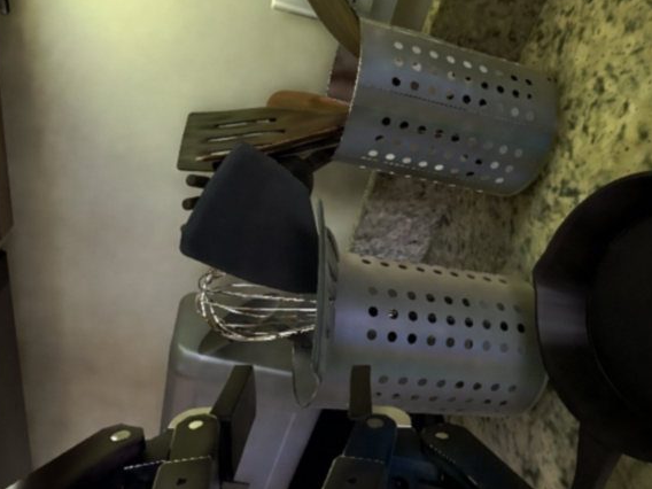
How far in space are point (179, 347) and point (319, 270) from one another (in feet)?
1.083

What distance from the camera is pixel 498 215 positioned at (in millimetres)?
458

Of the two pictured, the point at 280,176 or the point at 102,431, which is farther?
the point at 280,176

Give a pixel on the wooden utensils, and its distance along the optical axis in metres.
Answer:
(299,142), 0.354 metres

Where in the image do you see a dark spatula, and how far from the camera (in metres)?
(234, 231), 0.299 metres

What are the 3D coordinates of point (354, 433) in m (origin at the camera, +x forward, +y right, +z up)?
(0.129, 0.008, -0.051)

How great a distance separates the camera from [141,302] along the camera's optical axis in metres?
0.638

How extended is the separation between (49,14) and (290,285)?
32.8 cm

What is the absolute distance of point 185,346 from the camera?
1.627ft

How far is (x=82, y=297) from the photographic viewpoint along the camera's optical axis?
2.047ft

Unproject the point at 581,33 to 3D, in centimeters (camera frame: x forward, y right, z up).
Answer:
(37.9, 21.1, 17.4)

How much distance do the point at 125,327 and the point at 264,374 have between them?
10.40 inches

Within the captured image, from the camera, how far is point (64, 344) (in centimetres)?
67.1

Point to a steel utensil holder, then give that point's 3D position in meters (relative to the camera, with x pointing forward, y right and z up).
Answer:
(519, 129), at (0.379, 0.158, 0.094)

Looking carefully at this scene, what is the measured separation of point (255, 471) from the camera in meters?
0.607

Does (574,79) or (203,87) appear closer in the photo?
(574,79)

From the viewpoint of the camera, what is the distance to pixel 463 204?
0.529m

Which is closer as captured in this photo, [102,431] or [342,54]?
[102,431]

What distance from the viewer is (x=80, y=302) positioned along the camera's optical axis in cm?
62.8

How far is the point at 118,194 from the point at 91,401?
1.246ft
